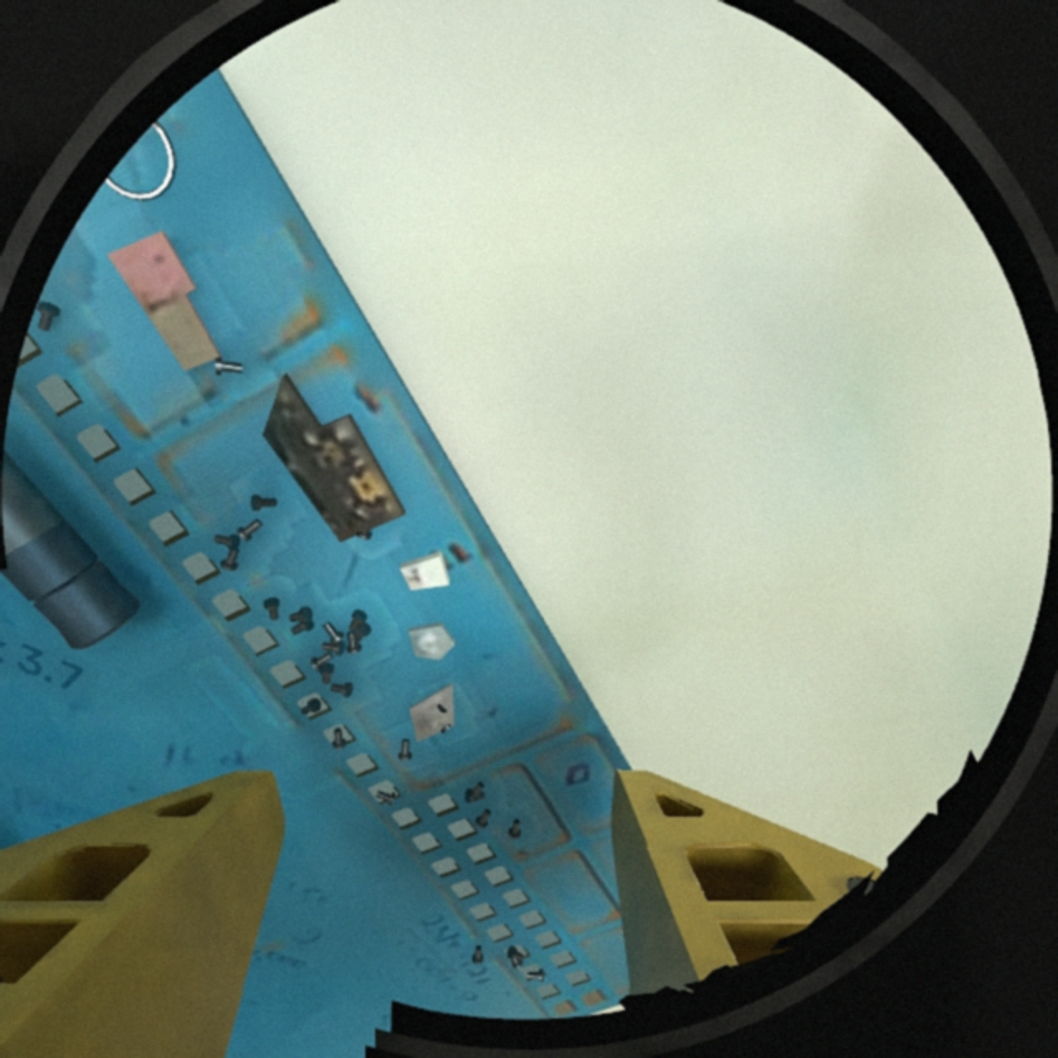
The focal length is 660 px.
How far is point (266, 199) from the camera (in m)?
0.092
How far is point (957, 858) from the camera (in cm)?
1.4
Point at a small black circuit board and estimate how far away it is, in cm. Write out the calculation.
Location: (354, 495)
Opposite edges: (279, 387), (379, 525)
Apparent size = √((379 - 279)² + (525 - 387)²) = 170 px
Real size ≈ 2.7 cm
Depth = focal length · real size / apparent size = 660 · 2.7 / 170 = 10.5 cm
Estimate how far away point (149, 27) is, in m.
0.013
